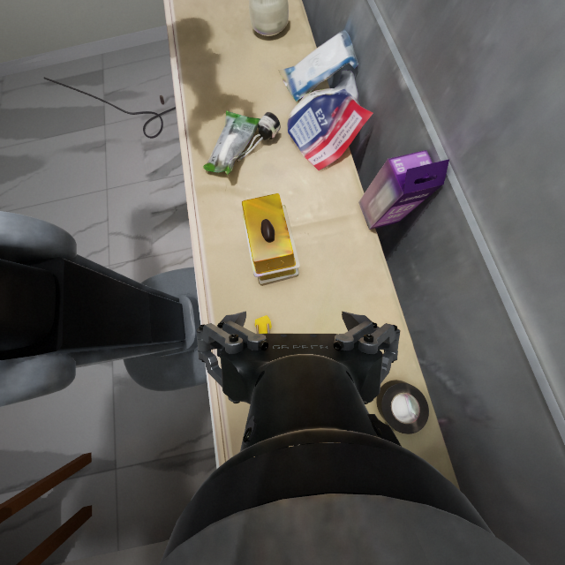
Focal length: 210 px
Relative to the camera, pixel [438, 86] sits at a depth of 262 millimetres.
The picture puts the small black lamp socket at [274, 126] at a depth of 400 millimetres.
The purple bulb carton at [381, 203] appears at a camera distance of 323 millimetres.
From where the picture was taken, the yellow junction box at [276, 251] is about 271 millimetres away.
